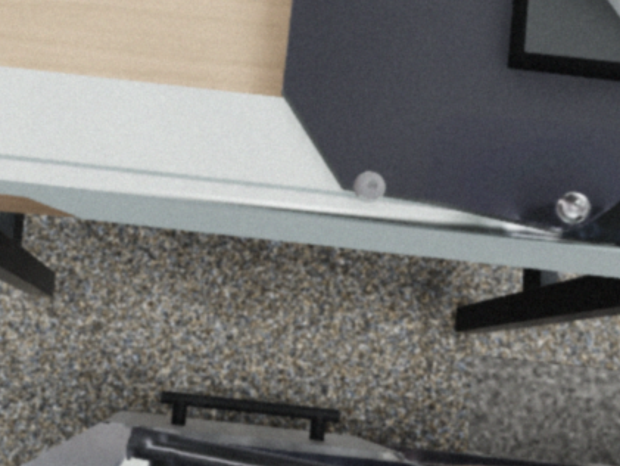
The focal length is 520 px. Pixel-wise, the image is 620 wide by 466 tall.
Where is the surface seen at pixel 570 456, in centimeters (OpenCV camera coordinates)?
(33.5, 31.9, 76.7)

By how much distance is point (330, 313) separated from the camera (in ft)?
2.428

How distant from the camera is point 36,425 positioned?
0.596 meters

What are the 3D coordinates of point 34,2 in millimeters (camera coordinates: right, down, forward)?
(-109, -86, 200)

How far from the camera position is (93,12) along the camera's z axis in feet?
0.671

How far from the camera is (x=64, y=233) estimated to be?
0.678 metres

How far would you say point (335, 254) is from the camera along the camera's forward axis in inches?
30.12

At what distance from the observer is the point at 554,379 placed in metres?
0.791

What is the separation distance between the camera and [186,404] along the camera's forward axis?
0.530 meters

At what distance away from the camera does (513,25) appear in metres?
0.216
